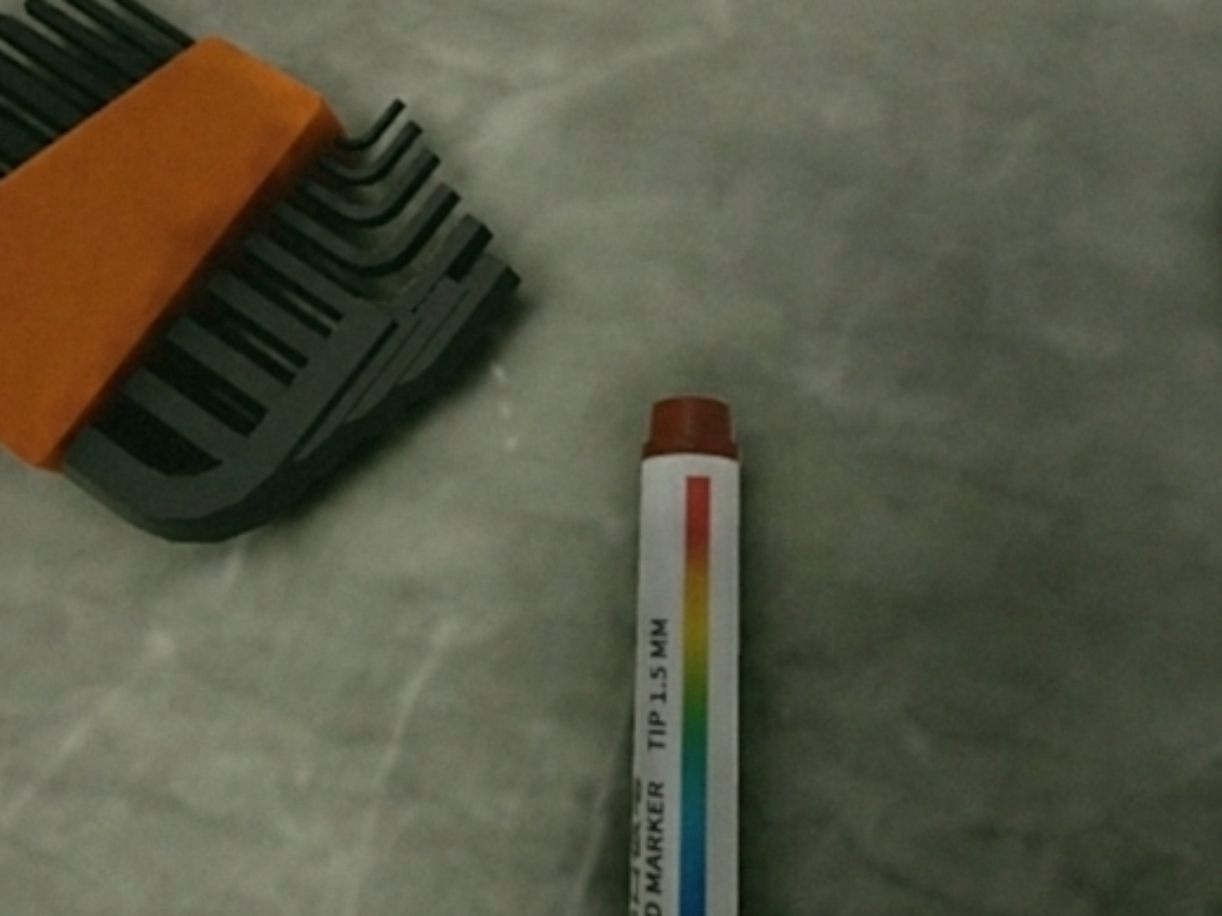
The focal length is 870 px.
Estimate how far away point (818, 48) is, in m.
0.11
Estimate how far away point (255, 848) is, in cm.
9.1
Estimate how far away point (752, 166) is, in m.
0.11
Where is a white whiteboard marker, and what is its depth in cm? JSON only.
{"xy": [683, 646], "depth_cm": 8.5}
